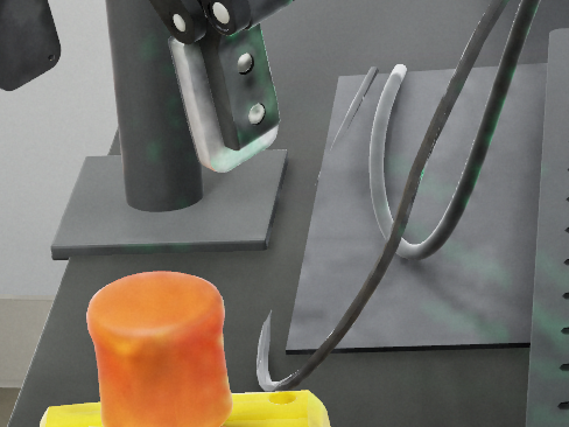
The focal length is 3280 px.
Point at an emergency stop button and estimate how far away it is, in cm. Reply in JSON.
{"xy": [177, 404], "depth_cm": 85.1}
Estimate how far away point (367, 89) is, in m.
1.248
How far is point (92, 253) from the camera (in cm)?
113.1
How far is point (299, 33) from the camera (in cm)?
131.2
